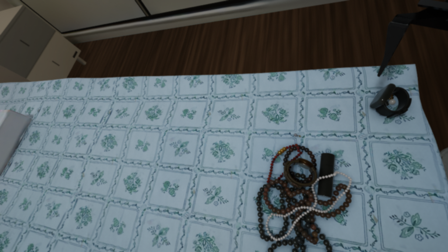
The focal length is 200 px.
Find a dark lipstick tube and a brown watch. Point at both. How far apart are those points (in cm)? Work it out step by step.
Dark lipstick tube: at (326, 184), depth ~ 31.4 cm
Brown watch: at (288, 178), depth ~ 32.8 cm
Gap across the image ~ 5.6 cm
Depth gap = 32.8 - 31.4 = 1.4 cm
Total distance = sqrt(gap across the image**2 + depth gap**2) = sqrt(5.6**2 + 1.4**2) = 5.8 cm
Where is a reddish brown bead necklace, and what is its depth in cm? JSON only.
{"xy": [313, 239], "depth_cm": 29.7}
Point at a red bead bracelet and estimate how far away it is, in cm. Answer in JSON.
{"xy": [279, 152], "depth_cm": 36.8}
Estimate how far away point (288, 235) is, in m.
0.314
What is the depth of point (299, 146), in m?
0.363
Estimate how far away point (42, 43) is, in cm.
126.3
